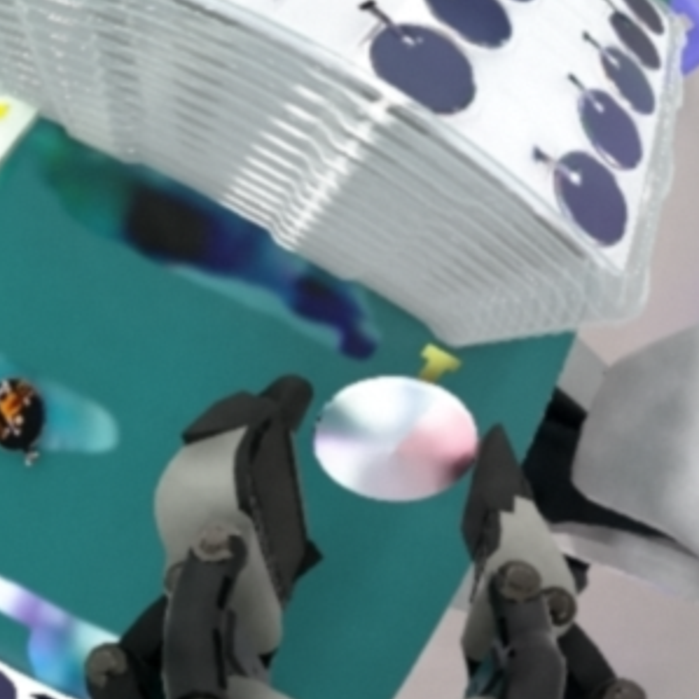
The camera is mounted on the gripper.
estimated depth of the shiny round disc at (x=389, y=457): 12.9 centimetres
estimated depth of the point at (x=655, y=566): 28.9 centimetres
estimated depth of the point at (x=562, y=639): 7.2 centimetres
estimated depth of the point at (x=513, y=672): 5.5 centimetres
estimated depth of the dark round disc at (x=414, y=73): 15.8 centimetres
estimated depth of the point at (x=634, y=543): 31.1 centimetres
